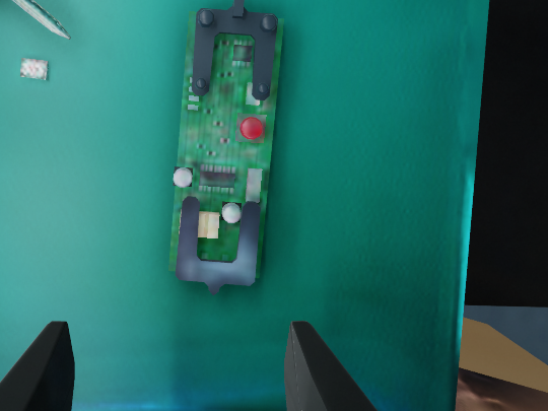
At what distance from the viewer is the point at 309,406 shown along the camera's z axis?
9.0 centimetres

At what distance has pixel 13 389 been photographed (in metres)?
0.08

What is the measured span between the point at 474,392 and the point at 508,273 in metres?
0.17

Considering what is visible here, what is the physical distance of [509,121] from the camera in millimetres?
669

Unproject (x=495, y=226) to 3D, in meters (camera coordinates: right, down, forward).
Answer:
(0.238, 0.022, 0.684)

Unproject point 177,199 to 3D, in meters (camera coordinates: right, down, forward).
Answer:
(-0.028, -0.002, 0.165)

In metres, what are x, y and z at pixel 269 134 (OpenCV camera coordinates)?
(-0.002, -0.020, 0.166)

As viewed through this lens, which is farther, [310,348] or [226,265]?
[226,265]

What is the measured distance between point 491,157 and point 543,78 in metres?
0.10

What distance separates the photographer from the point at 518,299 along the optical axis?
2.295ft

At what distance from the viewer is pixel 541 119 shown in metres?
0.67

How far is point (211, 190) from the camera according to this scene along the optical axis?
0.546 feet

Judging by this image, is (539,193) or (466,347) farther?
(466,347)

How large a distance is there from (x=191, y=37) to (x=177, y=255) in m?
0.06

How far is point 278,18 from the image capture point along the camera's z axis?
16.2 cm

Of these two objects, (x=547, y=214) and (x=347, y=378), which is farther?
(x=547, y=214)

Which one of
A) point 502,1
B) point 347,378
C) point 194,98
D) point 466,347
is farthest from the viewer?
point 466,347

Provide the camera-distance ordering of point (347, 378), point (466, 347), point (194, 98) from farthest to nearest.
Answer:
point (466, 347) > point (194, 98) > point (347, 378)

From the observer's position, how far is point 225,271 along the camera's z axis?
6.42 inches

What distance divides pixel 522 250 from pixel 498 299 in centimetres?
6.1

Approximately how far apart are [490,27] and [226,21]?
1.859ft

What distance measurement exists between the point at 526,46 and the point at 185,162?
1.952 ft

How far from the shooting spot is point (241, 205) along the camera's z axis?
0.17 meters
